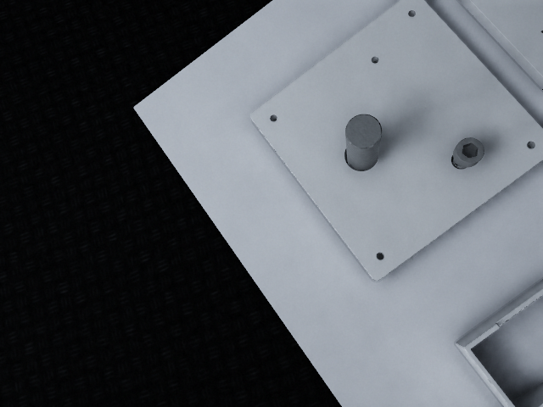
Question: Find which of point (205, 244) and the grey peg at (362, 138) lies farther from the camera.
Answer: point (205, 244)

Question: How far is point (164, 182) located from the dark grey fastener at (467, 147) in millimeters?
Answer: 161

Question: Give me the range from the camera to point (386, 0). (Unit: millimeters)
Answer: 280

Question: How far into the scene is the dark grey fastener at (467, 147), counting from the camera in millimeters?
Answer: 238

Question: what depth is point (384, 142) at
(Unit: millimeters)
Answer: 260

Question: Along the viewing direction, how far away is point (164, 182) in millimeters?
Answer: 291

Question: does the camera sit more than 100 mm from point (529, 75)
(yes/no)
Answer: yes

